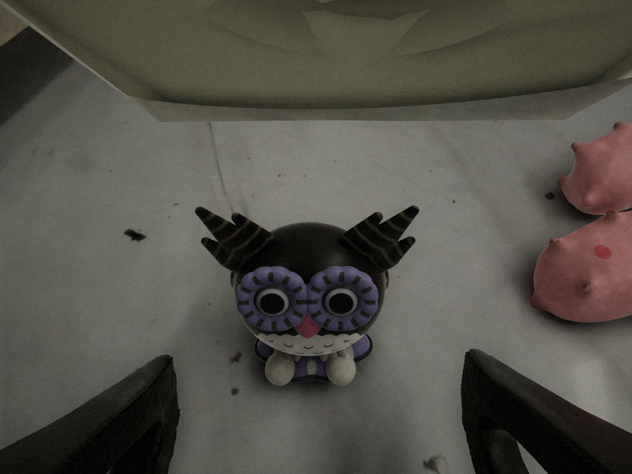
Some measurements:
What's the distance from my viewpoint to pixel column 295, row 363? Reply in plain English.
I'd say 126 millimetres.
Out of pixel column 345, row 220 and pixel column 276, row 319, which is closer in? Reply in plain English.
The nearer one is pixel column 276, row 319.
How much further from the camera does pixel column 334, row 131 appear to be than pixel column 437, row 207? Reply in plain English.
About 29 millimetres further away.
